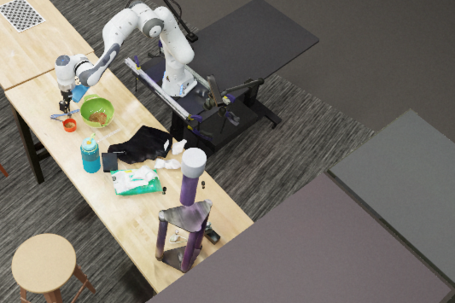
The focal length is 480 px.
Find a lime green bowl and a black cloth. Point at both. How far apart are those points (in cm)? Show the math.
Lime green bowl: pixel (85, 113), depth ≈ 269.2 cm
Black cloth: pixel (158, 140), depth ≈ 263.1 cm
Difference in the image plane ≈ 44.1 cm
Depth difference = 269.2 − 263.1 = 6.1 cm
Total distance = √(difference in the image plane² + depth difference²) = √(44.1² + 6.1²) = 44.5 cm
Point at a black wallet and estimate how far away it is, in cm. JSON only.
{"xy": [109, 160], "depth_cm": 253.0}
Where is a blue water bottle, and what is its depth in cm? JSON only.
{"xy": [88, 159], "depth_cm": 239.1}
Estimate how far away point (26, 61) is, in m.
2.919
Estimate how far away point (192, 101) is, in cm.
289.0
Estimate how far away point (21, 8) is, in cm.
317.5
